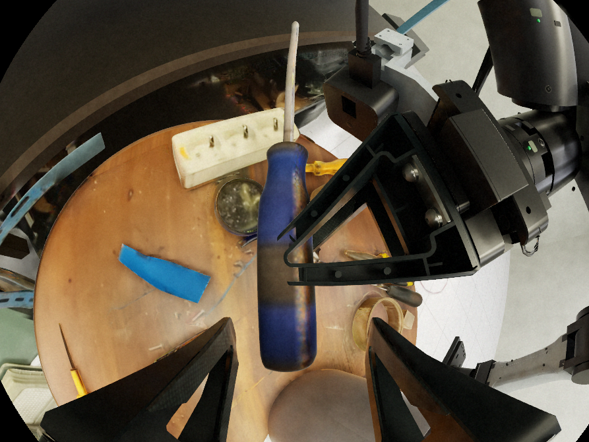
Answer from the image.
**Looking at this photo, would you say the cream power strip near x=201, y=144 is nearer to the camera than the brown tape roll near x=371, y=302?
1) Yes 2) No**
1)

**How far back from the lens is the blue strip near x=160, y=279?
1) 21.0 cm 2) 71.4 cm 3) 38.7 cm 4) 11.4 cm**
1)

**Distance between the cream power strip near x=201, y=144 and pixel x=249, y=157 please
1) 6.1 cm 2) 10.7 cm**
1)

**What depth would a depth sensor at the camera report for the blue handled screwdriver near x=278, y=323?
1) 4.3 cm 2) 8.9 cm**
2)

